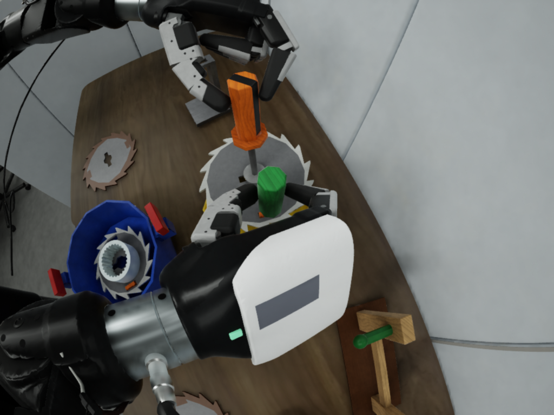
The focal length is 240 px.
Judging by depth only, is the rack at pixel [377, 363] nearer to the viewer than the white ring at pixel [107, 266]? Reply YES or NO. -> YES
Distance from the surface at [171, 302] to the white ring at pixel [107, 266]? -> 32.5 cm
Compute the norm of the vector from the rack at pixel [377, 363] to the small blade at pixel [121, 234]. -> 46.6 cm
